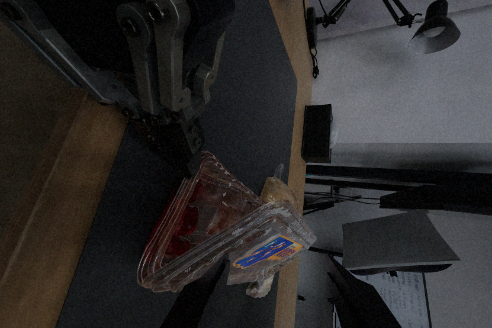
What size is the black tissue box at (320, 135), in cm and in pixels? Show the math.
Actual size ≈ 21.5 cm
Opposite edges: (318, 162), (323, 104)
Size in the image = sqrt((323 - 318)^2 + (162 - 104)^2) = 58 px
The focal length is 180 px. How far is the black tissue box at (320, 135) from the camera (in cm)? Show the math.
Distance = focal length * actual size / size in the image = 180 * 21.5 / 58 = 66.7 cm
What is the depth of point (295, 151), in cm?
56.0
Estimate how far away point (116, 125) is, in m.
0.118
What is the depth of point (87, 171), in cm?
10.6
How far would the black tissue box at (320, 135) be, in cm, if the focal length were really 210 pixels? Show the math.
Distance = focal length * actual size / size in the image = 210 * 21.5 / 58 = 77.8 cm
